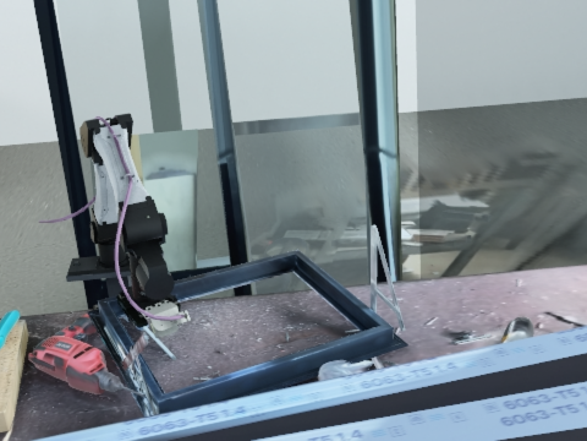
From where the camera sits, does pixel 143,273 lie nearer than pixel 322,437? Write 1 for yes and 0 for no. 0
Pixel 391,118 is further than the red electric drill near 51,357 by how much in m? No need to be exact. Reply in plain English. Looks like 1.2 meters.
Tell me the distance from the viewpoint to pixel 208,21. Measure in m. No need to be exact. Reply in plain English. 2.4 meters or so.
